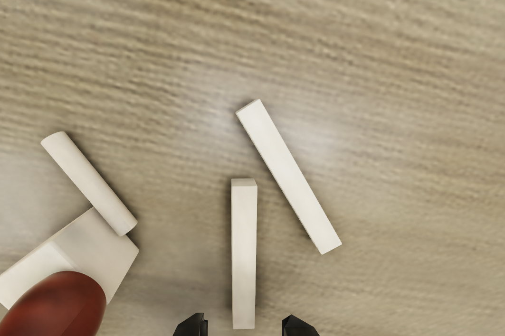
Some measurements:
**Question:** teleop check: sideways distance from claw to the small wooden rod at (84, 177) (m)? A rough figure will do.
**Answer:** 0.06 left

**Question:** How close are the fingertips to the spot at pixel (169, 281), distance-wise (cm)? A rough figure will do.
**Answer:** 4

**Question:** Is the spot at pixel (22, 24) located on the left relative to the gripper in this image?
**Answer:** yes

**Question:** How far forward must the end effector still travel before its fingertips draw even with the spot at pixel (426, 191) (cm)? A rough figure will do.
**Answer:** 2

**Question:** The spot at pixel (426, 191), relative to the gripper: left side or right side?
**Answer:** right

